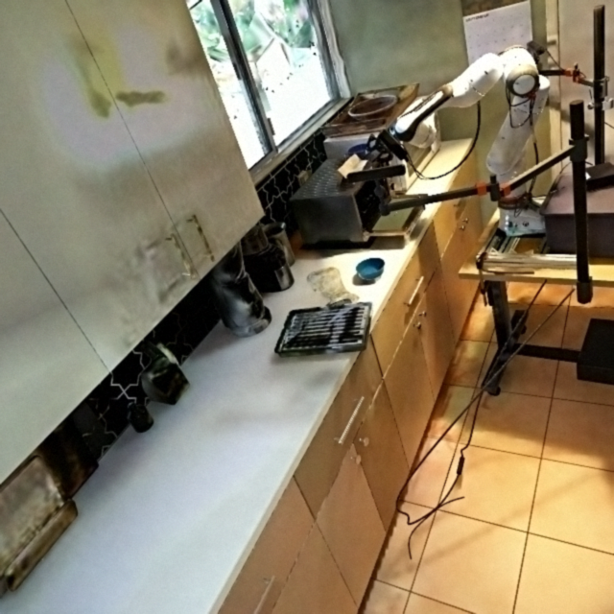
(1) how far away is the drawer located at x=442, y=220 from the camera in this shot
Report lengths in centimetres. No need to be exact. Number only.
Solution: 250
(2) Please verify whether the lens is less than 300 centimeters from the dark jar located at x=138, y=420. (Y/N)
Solution: Y.
(3) Where along the depth axis is the surface at x=558, y=461, counting from the camera (centimetres)? No need to be exact. Number only.
Solution: 223
(4) Check which of the surface at x=313, y=379 and the surface at x=467, y=544 is farther from the camera.
Solution: surface at x=467, y=544
(5) What's the depth to the rectangular slatted rack located at x=327, y=332 (centimetres)? No need to be exact. Number only.
Solution: 182
